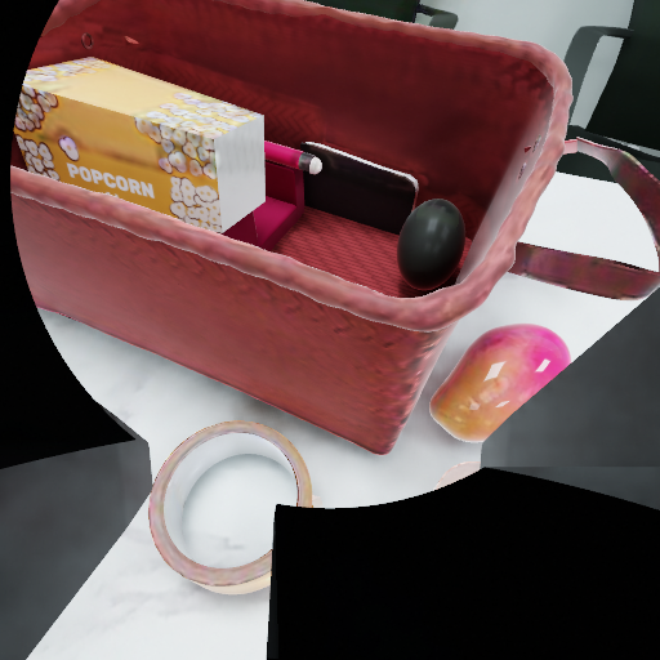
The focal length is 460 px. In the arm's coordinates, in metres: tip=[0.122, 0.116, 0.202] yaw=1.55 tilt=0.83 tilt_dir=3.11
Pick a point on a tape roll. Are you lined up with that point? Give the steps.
Tape roll: pixel (257, 572)
Going straight down, the gripper lands at: (321, 582)
Gap right in the picture ≈ -0.034 m
Gap up in the picture ≈ 0.000 m
Picture right, in the arm's axes = (cos(yaw), sin(yaw)) = (cos(1.55), sin(1.55)) = (0.021, 1.000)
Picture up, in the arm's axes = (-sin(yaw), cos(yaw)) = (-1.000, 0.021)
Move = gap right × picture right + gap up × picture up = -0.034 × (0.021, 1.000) + 0.000 × (-1.000, 0.021) = (-0.001, -0.034) m
Goal = tip + move = (0.122, 0.116) + (-0.001, -0.034) = (0.121, 0.082) m
Length of the move = √((-0.001)² + (-0.034)²) = 0.034 m
Lined up (within 0.02 m)? 0.034 ≥ 0.02, so no
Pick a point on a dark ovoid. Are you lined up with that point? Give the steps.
Dark ovoid: pixel (441, 221)
Going straight down, the gripper lands at: (321, 582)
Gap right in the picture ≈ 0.090 m
Gap up in the picture ≈ 0.232 m
Picture right, in the arm's axes = (cos(yaw), sin(yaw)) = (cos(1.55), sin(1.55)) = (0.021, 1.000)
Picture up, in the arm's axes = (-sin(yaw), cos(yaw)) = (-1.000, 0.021)
Move = gap right × picture right + gap up × picture up = 0.090 × (0.021, 1.000) + 0.232 × (-1.000, 0.021) = (-0.230, 0.095) m
Goal = tip + move = (0.122, 0.116) + (-0.230, 0.095) = (-0.108, 0.211) m
Length of the move = √((-0.230)² + 0.095²) = 0.249 m
Lined up (within 0.02 m)? 0.249 ≥ 0.02, so no
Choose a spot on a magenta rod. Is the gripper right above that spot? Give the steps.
Magenta rod: pixel (299, 160)
Going straight down, the gripper lands at: (321, 582)
Gap right in the picture ≈ -0.019 m
Gap up in the picture ≈ 0.312 m
Picture right, in the arm's axes = (cos(yaw), sin(yaw)) = (cos(1.55), sin(1.55)) = (0.021, 1.000)
Picture up, in the arm's axes = (-sin(yaw), cos(yaw)) = (-1.000, 0.021)
Move = gap right × picture right + gap up × picture up = -0.019 × (0.021, 1.000) + 0.312 × (-1.000, 0.021) = (-0.312, -0.012) m
Goal = tip + move = (0.122, 0.116) + (-0.312, -0.012) = (-0.190, 0.104) m
Length of the move = √((-0.312)² + (-0.012)²) = 0.312 m
Lined up (within 0.02 m)? 0.312 ≥ 0.02, so no
